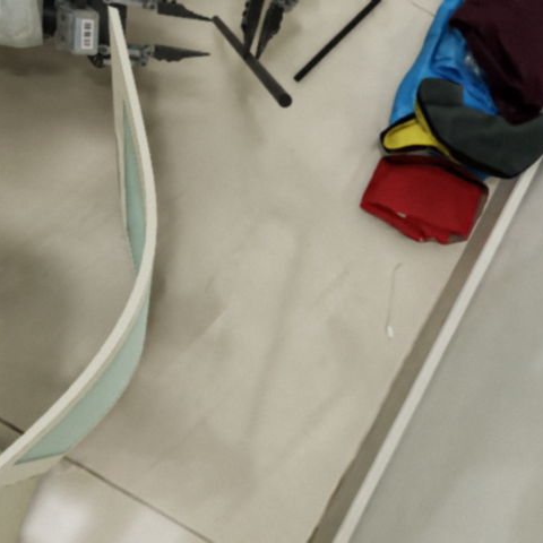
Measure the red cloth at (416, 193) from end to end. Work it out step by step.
Actual size ≈ 16.3 cm
Endpoints: (374, 172), (476, 223)
Size in pixels = √((476 - 374)² + (223 - 172)²) = 114 px
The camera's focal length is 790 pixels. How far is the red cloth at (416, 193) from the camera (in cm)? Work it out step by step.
Depth = focal length · actual size / size in pixels = 790 · 16.3 / 114 = 113.0 cm
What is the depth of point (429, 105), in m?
1.090
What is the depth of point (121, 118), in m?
0.675
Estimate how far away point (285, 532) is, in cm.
102.2
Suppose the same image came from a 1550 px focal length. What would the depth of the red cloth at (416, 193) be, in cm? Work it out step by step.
Depth = focal length · actual size / size in pixels = 1550 · 16.3 / 114 = 221.6 cm
